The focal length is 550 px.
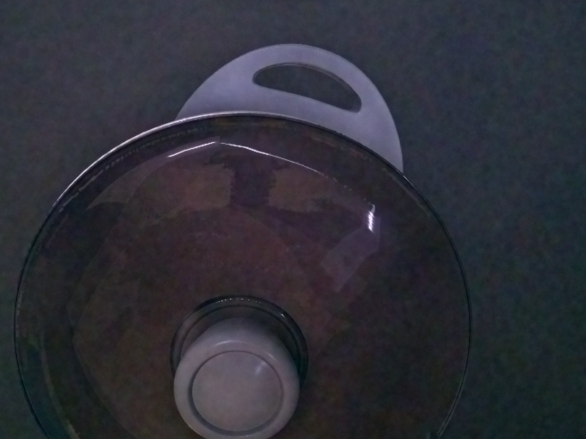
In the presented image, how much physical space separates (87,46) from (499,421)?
0.668 feet

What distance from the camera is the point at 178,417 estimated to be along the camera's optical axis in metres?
0.134

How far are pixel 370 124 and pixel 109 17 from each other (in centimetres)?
9.6

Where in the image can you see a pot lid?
[190,336]

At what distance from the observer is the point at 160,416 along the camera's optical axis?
0.134 meters

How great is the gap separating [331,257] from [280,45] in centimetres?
5.4

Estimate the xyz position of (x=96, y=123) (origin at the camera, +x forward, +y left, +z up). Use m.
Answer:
(0.184, 0.067, 0.032)

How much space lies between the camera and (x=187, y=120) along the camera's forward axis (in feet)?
0.414

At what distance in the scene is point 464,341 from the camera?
0.459 feet

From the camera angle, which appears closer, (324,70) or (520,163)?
(324,70)

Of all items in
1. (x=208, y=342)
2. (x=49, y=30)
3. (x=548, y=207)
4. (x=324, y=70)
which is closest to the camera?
(x=208, y=342)

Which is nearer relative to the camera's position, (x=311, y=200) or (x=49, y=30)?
(x=311, y=200)

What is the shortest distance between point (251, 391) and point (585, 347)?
15.4 centimetres

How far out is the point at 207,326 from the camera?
0.128 metres

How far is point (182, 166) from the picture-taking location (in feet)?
0.403

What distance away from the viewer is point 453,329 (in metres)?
0.137

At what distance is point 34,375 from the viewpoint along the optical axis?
13.5 cm

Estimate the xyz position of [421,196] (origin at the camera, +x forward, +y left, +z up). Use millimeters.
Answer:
(133, -31, 5)
